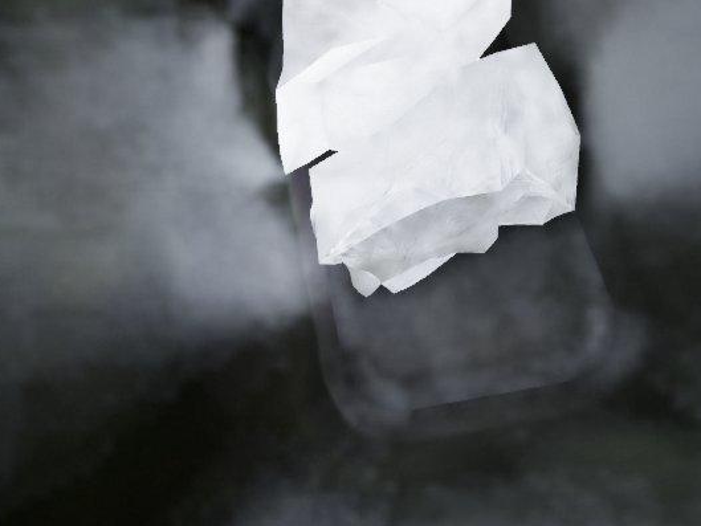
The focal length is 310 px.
Query: Is the spot at pixel (636, 235) less than 5 cm from the camera? (yes/no)
Result: no
Query: How far is the spot at pixel (636, 235) to the spot at pixel (696, 187)?
Result: roughly 2.2 cm
Query: Please give distance of the spot at pixel (583, 3) from the spot at pixel (533, 485).
Result: roughly 12.4 cm
